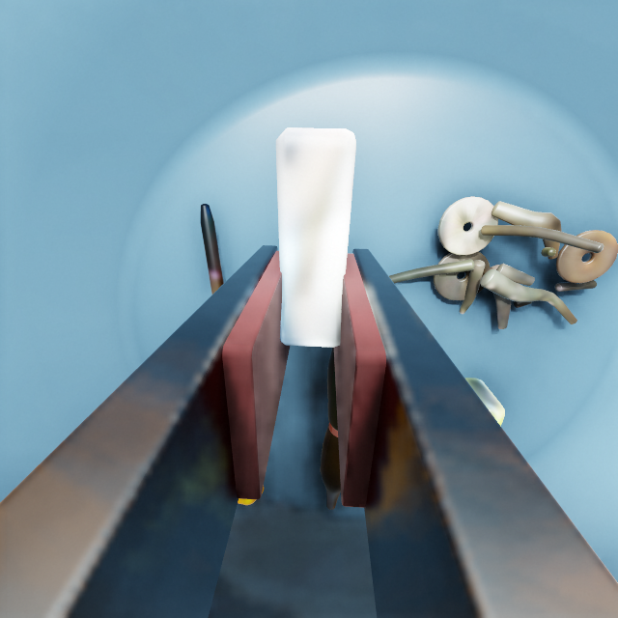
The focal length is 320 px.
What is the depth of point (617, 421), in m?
0.136
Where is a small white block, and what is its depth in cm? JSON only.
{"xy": [312, 313], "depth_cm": 5.6}
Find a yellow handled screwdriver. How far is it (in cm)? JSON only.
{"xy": [212, 246], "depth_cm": 11.5}
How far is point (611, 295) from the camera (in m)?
0.121
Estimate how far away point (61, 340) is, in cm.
12.3
